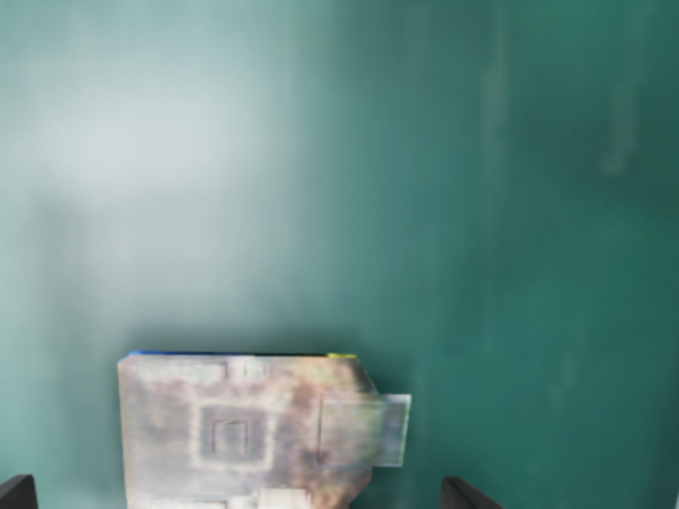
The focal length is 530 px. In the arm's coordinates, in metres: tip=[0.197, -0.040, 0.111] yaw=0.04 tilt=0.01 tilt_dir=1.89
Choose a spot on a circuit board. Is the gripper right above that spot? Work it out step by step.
Circuit board: pixel (273, 453)
Going straight down, the gripper lands at: (241, 444)
Gap right in the picture ≈ 0.007 m
Gap up in the picture ≈ -0.002 m
Picture right, in the arm's axes = (cos(yaw), sin(yaw)) = (cos(0.04), sin(0.04)) = (0.999, 0.040)
Picture up, in the arm's axes = (-sin(yaw), cos(yaw)) = (-0.040, 0.999)
Move = gap right × picture right + gap up × picture up = 0.007 × (0.999, 0.040) + (-0.002) × (-0.040, 0.999) = (0.007, -0.002) m
Goal = tip + move = (0.197, -0.040) + (0.007, -0.002) = (0.204, -0.042) m
Distance to move = √(0.007² + (-0.002)²) = 0.007 m
Lined up (within 0.02 m)? 0.007 < 0.02, so yes
